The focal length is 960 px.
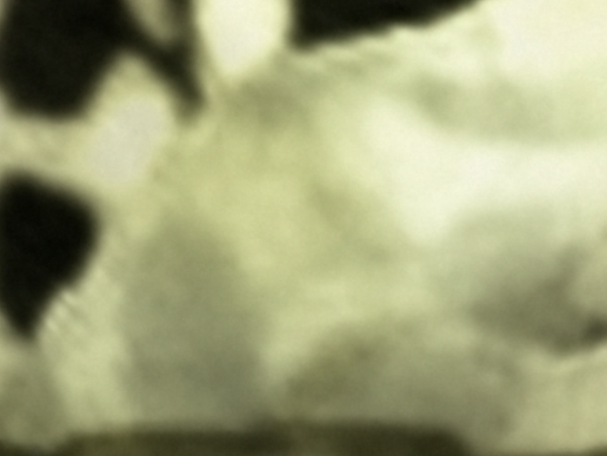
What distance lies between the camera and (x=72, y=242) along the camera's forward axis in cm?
11.4

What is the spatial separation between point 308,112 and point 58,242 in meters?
0.033

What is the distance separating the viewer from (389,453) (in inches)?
4.49

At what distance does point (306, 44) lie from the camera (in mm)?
110

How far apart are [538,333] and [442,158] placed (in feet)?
0.076

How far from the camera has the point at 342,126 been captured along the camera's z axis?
0.361 feet

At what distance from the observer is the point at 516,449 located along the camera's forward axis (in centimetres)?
11.2

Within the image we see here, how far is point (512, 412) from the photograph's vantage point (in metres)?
0.111

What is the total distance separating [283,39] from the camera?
0.110m

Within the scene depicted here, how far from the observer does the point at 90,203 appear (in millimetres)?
114

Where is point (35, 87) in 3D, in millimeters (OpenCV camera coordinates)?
(-31, -17, 113)

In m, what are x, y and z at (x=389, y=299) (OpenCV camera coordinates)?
(0.010, 0.008, 0.109)

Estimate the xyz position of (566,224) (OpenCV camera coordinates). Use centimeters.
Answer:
(3.0, 0.0, 10.9)

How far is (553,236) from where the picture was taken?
10.9 cm
